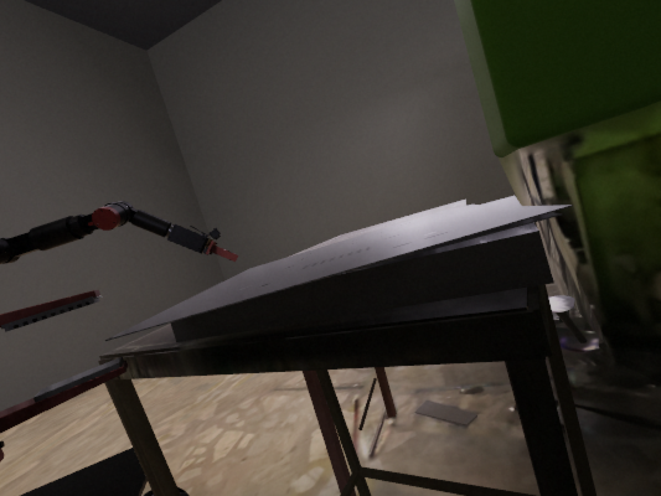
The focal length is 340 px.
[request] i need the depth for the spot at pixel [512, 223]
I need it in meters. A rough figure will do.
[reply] 0.19 m.
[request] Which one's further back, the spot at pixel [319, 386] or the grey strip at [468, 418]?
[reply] The grey strip at [468, 418].
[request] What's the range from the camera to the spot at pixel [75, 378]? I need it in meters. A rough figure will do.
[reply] 0.20 m.
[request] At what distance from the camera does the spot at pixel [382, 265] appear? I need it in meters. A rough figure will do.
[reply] 0.20 m.
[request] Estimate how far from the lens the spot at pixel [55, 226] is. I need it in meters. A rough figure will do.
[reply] 0.83 m.
